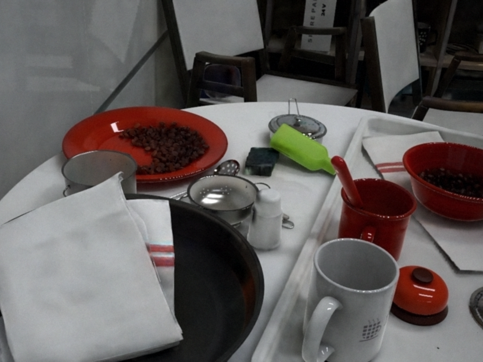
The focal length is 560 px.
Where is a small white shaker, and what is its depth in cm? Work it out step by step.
Position in the image: (270, 204)
Opposite edges: (263, 249), (266, 188)
Size in the image = √((266 − 263)² + (249 − 188)²) = 61 px
Real size ≈ 7.8 cm
Depth = focal length × real size / size in the image = 560 × 7.8 / 61 = 71.6 cm
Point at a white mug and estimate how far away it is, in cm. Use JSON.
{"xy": [361, 278], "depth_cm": 58.2}
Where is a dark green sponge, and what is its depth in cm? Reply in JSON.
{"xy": [264, 167], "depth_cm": 85.4}
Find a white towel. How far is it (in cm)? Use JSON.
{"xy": [52, 282], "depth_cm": 52.5}
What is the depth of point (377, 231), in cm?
64.6
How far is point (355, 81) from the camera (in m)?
2.456
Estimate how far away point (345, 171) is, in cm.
59.5
